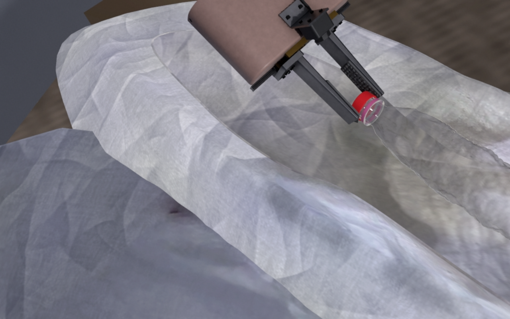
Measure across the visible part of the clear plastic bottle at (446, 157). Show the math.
Physical size ≈ 5.5 cm
Edge pixels: (427, 185), (462, 136)
Size in the image = √((462 - 427)² + (185 - 136)²) = 60 px
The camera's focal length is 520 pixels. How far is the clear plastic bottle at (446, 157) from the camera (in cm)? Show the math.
Distance from the camera = focal length · physical size / size in the image = 520 · 5.5 / 60 = 47.7 cm
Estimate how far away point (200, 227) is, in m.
0.550
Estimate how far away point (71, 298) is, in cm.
54.0
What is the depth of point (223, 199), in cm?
52.1
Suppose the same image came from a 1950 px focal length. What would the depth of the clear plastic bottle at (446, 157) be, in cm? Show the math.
Distance from the camera = focal length · physical size / size in the image = 1950 · 5.5 / 60 = 178.8 cm
